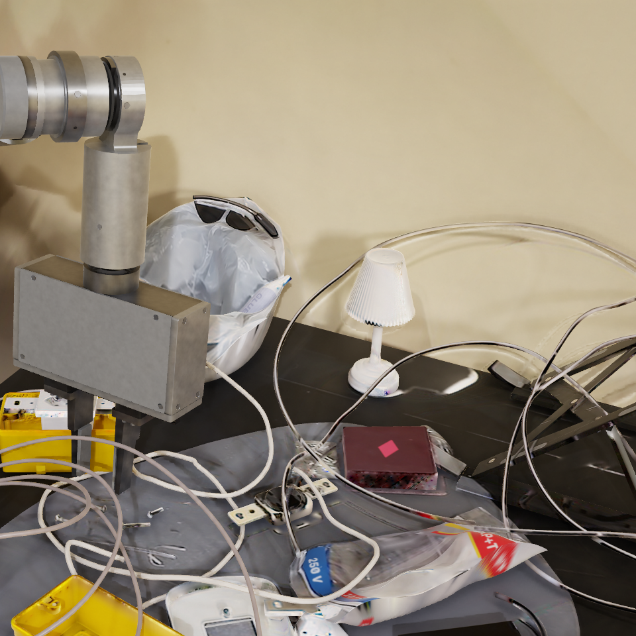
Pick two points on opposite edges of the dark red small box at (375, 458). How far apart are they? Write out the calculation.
True size ~ 7.6 cm
Edges: (343, 458), (433, 458)
Size in pixels = 433 - 343 = 90 px
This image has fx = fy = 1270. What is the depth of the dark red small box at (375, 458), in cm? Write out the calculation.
Depth = focal length * true size / size in pixels = 1270 * 7.6 / 90 = 107.2 cm
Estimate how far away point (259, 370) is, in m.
1.220
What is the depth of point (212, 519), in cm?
86.4
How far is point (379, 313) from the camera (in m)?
1.131
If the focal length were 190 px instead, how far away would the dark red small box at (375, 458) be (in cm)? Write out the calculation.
Depth = focal length * true size / size in pixels = 190 * 7.6 / 90 = 16.0 cm
